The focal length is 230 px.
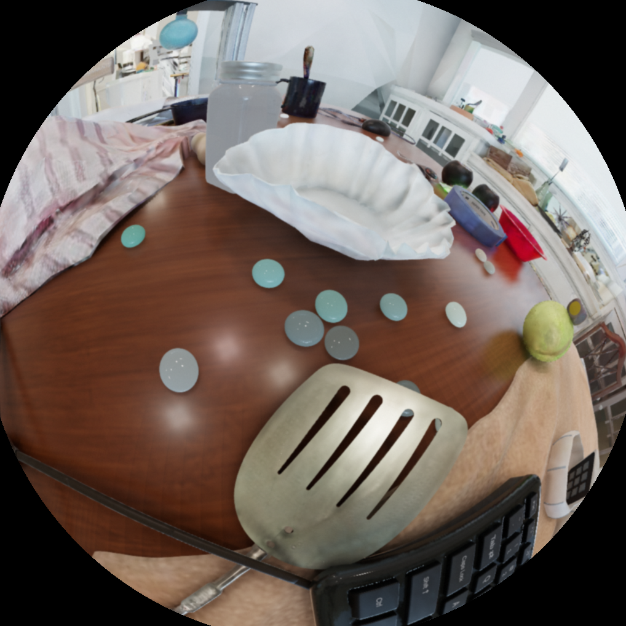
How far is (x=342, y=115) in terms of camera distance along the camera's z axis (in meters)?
0.51

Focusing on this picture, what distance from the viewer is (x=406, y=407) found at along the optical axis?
7.5cm

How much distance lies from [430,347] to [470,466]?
0.259 feet

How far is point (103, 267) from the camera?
0.10 m

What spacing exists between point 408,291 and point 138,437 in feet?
0.59

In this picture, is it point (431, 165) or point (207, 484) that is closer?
point (207, 484)

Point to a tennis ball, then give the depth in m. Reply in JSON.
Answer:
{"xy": [540, 323], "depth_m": 0.139}

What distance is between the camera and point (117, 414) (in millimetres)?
69

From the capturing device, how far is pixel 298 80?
0.29 metres

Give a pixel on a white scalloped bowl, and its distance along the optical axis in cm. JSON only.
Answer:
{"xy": [350, 194], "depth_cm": 19.4}

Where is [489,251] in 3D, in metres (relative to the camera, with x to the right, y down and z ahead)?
(0.256, -0.090, 0.252)

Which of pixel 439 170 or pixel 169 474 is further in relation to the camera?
pixel 439 170

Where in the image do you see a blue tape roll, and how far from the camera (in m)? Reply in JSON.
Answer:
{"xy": [480, 228], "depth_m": 0.237}

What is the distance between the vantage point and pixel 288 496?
65 mm

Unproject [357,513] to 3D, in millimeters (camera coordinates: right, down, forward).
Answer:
(16, 72, 58)

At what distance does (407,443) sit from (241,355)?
0.08 meters

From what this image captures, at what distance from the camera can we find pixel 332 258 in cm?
14.8

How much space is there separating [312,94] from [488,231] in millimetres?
436

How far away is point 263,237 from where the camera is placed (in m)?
0.14

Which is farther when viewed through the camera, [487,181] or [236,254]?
[487,181]
